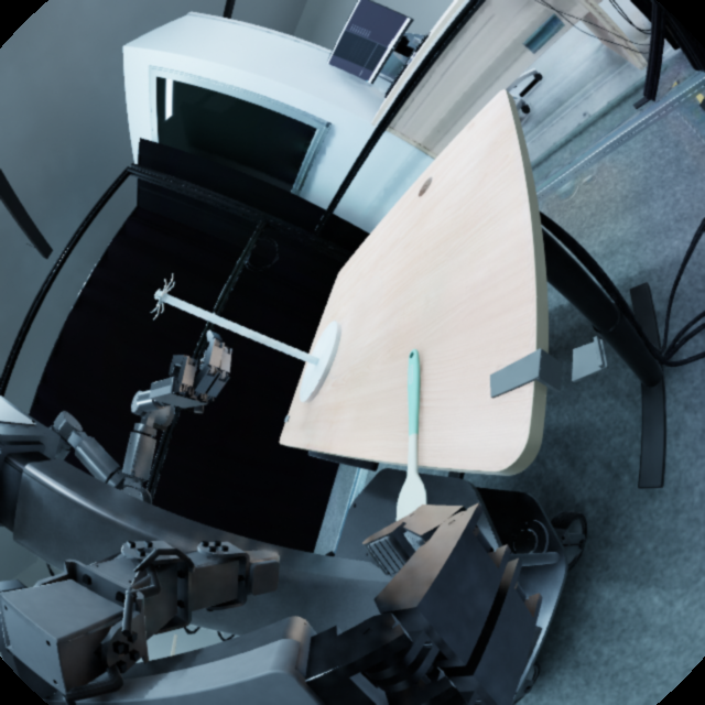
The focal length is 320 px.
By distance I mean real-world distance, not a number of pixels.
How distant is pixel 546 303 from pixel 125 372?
2063 millimetres

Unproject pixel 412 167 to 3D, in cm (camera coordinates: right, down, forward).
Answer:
(33.3, -102.5, 156.0)

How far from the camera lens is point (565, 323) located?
0.819 m

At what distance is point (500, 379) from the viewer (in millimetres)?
211

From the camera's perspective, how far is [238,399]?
5.983 ft

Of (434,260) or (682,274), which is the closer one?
(434,260)

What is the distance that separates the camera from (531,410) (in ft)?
0.582

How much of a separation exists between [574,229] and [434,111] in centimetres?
87.1

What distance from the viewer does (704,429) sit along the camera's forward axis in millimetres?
344

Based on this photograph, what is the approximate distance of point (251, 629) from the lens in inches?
13.06

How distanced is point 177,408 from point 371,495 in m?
1.068

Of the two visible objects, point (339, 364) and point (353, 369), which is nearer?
point (353, 369)

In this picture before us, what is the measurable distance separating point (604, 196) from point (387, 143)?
1126 mm

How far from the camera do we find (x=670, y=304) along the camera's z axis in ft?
1.594

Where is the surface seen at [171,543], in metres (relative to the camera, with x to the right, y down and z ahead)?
(-0.245, 0.258, 0.332)

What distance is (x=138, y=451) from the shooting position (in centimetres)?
63.6

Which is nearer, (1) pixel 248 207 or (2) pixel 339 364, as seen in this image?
(2) pixel 339 364
